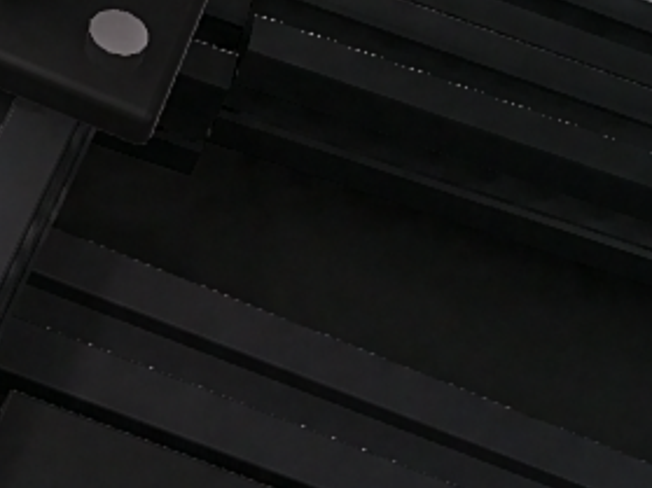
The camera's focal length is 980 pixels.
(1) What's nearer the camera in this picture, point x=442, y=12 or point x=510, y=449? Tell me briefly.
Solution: Point x=510, y=449, by the look of it.
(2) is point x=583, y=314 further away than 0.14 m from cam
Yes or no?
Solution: yes
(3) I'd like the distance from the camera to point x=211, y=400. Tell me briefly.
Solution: Somewhere near 0.167 m.
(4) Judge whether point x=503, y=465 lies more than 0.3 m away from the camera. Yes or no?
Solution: no
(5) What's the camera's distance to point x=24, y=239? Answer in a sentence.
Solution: Point x=24, y=239 sits about 0.136 m away.
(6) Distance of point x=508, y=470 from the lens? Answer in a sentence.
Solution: The depth is 0.188 m.
